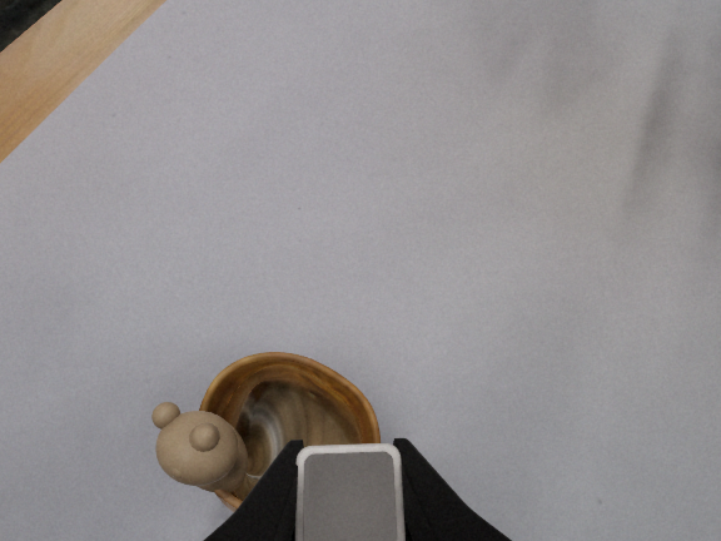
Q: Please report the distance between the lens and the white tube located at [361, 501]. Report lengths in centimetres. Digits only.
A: 10.5
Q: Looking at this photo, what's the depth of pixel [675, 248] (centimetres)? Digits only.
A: 34.7
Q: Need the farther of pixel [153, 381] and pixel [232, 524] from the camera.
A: pixel [153, 381]
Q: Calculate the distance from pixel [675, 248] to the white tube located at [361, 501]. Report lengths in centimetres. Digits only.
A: 32.9
